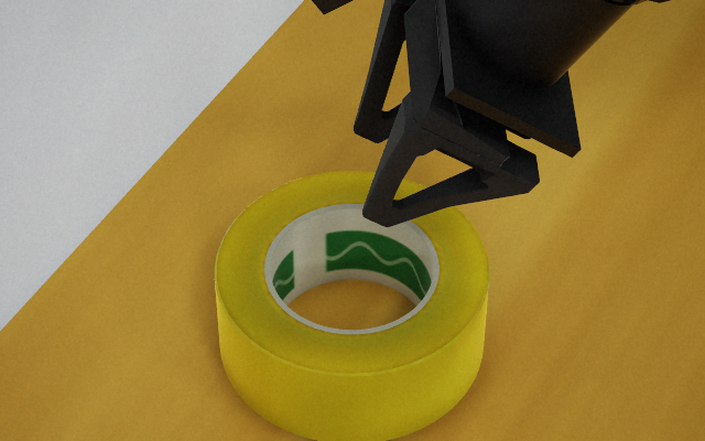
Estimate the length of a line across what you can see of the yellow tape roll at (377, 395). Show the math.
Actual span ≈ 12.5 cm
Opposite edges: (217, 305), (486, 305)
Span in the image = 486 - 217 = 269 px
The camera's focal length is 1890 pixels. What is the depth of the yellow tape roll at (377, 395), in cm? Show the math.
Distance from the camera = focal length · actual span / span in the image = 1890 · 12.5 / 269 = 87.8 cm
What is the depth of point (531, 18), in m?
0.76
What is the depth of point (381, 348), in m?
0.85
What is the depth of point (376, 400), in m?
0.86
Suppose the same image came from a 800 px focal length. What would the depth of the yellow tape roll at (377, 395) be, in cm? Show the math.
Distance from the camera = focal length · actual span / span in the image = 800 · 12.5 / 269 = 37.2 cm
